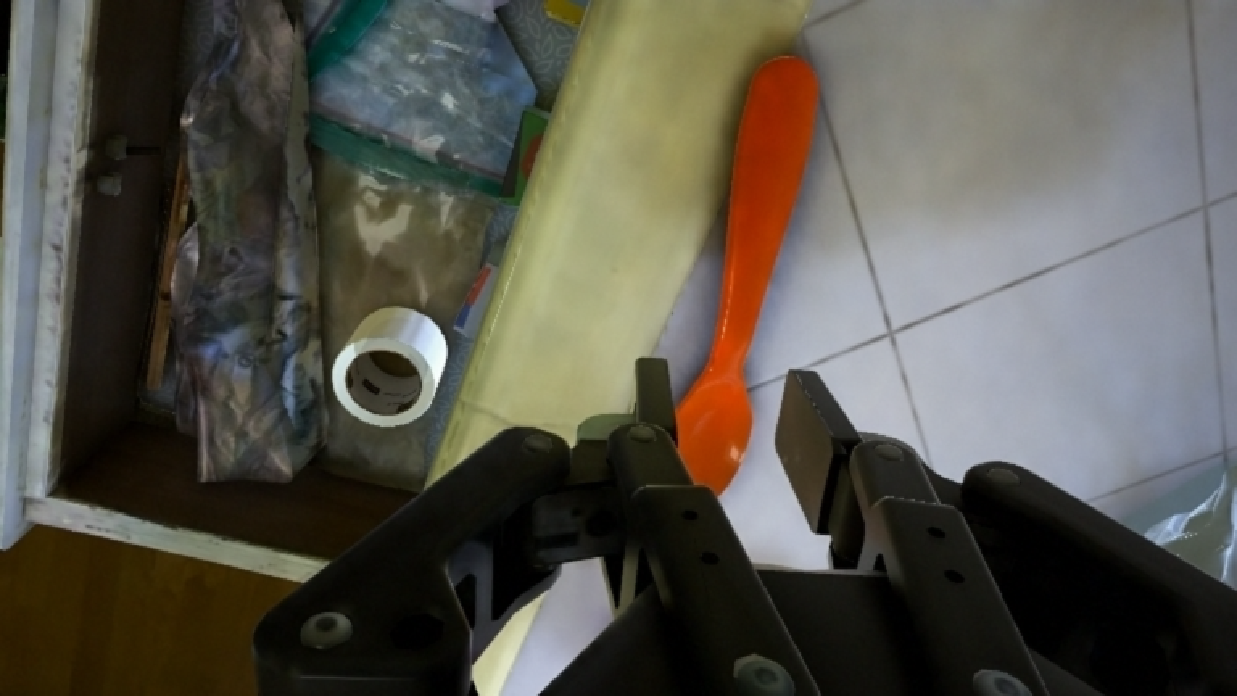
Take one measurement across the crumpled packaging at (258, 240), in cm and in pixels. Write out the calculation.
Physical size ≈ 8.0 cm
Edges: (177, 245), (316, 238)
Size in pixels = √((316 - 177)² + (245 - 238)²) = 139 px
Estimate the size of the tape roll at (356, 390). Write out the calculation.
Physical size ≈ 7.2 cm
Edges: (369, 423), (407, 309)
Size in pixels = √((407 - 369)² + (423 - 309)²) = 120 px
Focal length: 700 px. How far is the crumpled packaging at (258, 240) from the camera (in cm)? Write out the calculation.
Distance = focal length · physical size / size in pixels = 700 · 8.0 / 139 = 40.3 cm
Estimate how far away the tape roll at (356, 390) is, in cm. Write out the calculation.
Distance = focal length · physical size / size in pixels = 700 · 7.2 / 120 = 42.0 cm
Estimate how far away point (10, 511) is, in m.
0.38
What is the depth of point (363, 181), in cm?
40.6
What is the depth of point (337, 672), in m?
0.07
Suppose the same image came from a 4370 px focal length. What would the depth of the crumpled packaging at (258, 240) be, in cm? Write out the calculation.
Distance = focal length · physical size / size in pixels = 4370 · 8.0 / 139 = 251.5 cm
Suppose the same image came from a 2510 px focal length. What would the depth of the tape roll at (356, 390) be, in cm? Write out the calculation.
Distance = focal length · physical size / size in pixels = 2510 · 7.2 / 120 = 150.6 cm
